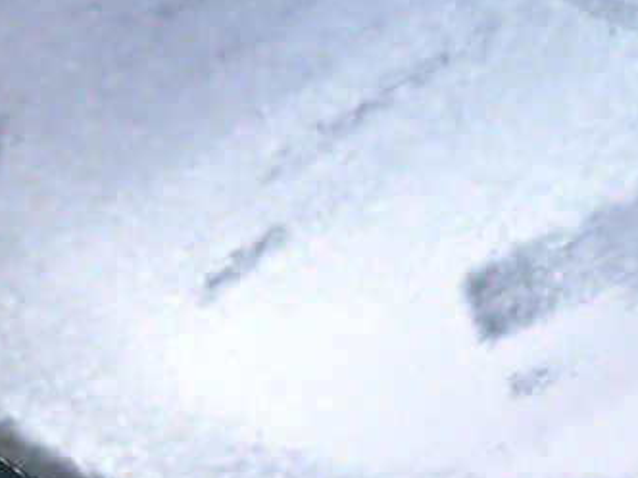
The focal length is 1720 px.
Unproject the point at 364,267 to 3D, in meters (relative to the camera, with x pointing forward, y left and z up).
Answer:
(0.150, -0.004, -0.003)

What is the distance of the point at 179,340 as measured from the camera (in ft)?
0.482

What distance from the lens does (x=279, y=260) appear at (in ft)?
0.482

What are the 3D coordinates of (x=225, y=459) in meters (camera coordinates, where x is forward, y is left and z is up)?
(0.154, 0.008, -0.020)

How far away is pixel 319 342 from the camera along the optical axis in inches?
5.99

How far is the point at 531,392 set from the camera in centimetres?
16.3

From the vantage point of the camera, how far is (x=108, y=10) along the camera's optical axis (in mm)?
131

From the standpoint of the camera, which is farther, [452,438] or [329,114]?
[452,438]

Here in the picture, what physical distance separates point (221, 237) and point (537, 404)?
39 mm

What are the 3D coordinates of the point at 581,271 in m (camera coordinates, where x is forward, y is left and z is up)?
(0.159, -0.024, -0.003)

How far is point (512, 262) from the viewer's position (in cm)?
15.6

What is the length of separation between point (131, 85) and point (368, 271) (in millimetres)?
29

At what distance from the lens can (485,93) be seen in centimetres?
14.7

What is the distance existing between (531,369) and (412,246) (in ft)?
0.065

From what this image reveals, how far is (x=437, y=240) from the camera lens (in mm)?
152

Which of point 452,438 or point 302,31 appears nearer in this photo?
point 302,31

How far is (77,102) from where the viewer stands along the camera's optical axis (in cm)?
13.4
